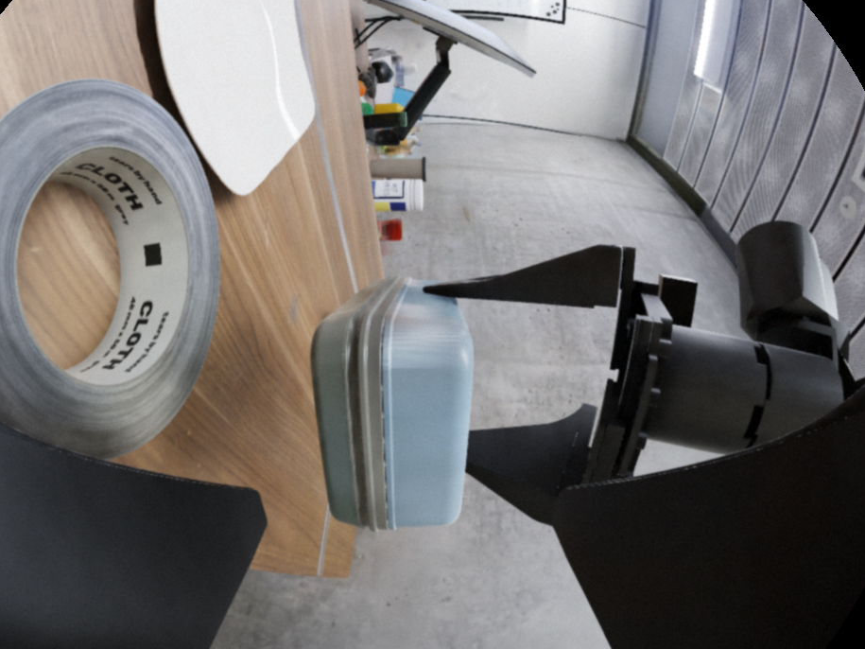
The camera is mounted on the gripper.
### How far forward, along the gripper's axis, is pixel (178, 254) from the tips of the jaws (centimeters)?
7.8 cm more.

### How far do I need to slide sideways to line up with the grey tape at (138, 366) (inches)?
Around 4.2 in to the left.

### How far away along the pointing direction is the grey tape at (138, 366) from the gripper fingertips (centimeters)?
4.4 cm or so.

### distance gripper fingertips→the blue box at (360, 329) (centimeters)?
Estimated at 4.9 cm.

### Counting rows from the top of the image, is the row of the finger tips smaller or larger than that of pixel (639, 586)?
The row number is smaller for the finger tips.

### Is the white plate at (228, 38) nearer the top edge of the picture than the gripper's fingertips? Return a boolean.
True.

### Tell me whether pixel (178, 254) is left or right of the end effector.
left

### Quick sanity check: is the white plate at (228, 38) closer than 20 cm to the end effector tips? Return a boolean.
false

